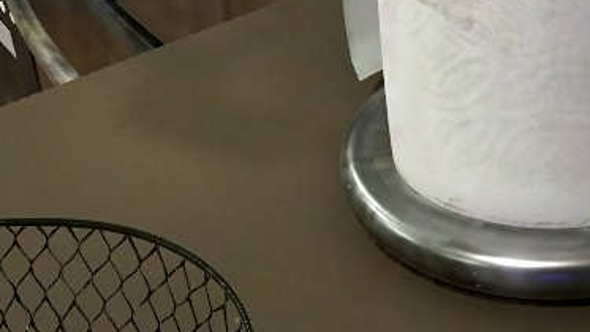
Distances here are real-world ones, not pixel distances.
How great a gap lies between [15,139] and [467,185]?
25.9 centimetres

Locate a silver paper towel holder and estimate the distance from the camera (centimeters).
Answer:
(381, 201), 60.5 centimeters

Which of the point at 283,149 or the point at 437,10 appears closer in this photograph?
the point at 437,10

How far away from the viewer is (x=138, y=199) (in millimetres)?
671

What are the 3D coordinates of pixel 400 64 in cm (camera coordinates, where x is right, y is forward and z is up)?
(4.3, 57.6, 4.1)

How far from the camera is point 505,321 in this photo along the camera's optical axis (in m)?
0.573

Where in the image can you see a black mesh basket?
[41, 222]

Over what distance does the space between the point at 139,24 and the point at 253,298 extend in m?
0.765

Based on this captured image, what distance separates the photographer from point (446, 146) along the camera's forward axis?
0.577 metres

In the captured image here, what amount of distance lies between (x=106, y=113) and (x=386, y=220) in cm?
20.3

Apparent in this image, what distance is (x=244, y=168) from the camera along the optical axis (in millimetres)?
683

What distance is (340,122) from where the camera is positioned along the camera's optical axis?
708mm

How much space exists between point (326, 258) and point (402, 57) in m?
0.100

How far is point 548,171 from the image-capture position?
0.563m

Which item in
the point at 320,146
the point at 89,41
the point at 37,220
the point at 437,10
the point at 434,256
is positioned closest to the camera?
the point at 37,220

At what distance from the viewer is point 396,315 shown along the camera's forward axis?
583mm

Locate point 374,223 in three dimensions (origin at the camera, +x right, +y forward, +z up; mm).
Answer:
(33, 603, -24)

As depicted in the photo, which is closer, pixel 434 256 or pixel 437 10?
pixel 437 10

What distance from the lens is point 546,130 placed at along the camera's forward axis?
0.552 metres
